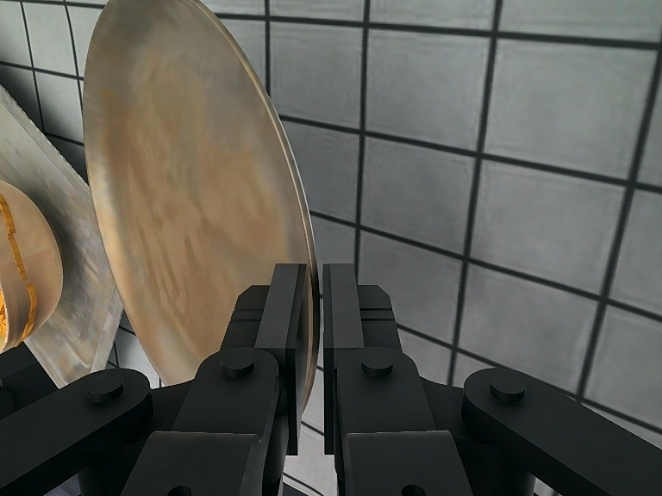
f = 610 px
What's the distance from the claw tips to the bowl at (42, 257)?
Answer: The gap is 0.286 m.
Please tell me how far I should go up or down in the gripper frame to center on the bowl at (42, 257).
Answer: The gripper should go 0.080 m down.
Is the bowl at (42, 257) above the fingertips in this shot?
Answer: Yes.
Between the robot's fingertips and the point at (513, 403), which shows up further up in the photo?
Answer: In the photo, the robot's fingertips appear further up.
